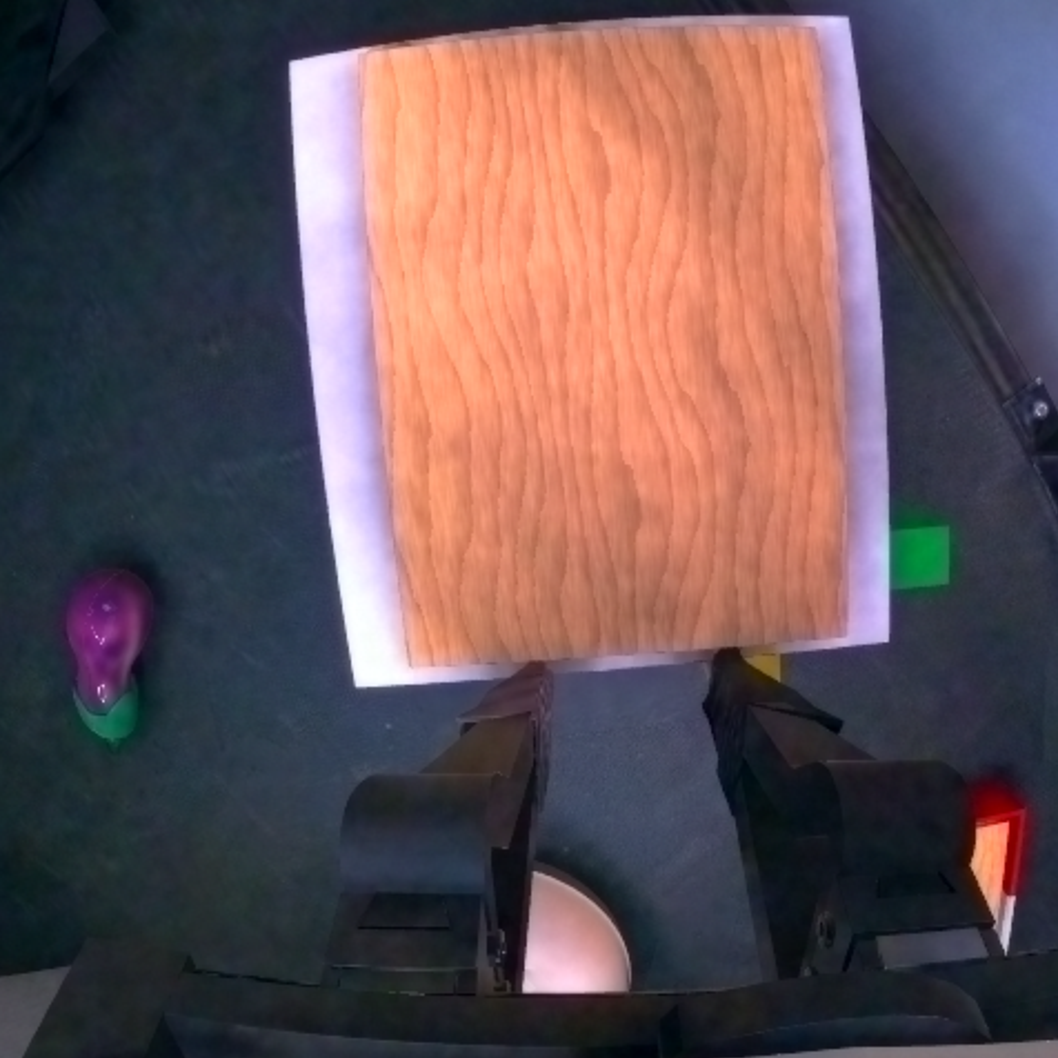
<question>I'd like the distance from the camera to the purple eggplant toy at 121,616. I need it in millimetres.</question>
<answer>About 328 millimetres.</answer>
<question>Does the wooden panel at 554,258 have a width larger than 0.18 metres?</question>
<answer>No</answer>
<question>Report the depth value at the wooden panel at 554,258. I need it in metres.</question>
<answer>It's 0.160 metres away.</answer>
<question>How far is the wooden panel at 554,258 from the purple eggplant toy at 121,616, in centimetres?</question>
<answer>Roughly 26.2 centimetres.</answer>
